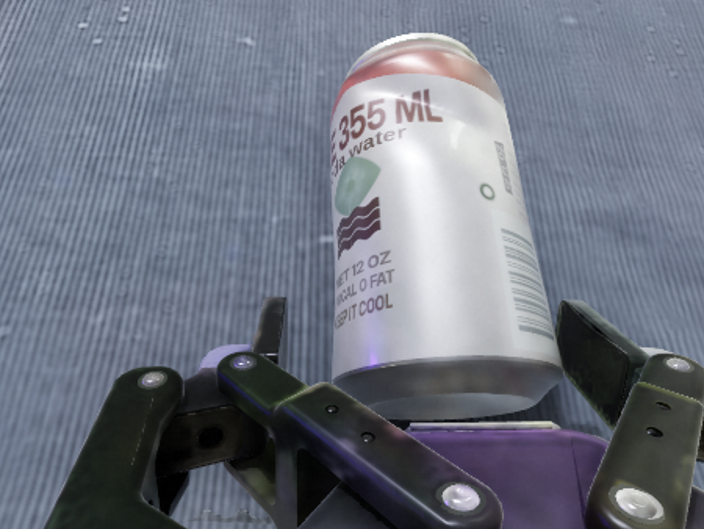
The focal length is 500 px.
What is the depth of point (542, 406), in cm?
17.7
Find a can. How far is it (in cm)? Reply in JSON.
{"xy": [488, 348], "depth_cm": 11.8}
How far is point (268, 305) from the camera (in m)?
0.145
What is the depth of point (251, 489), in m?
0.107
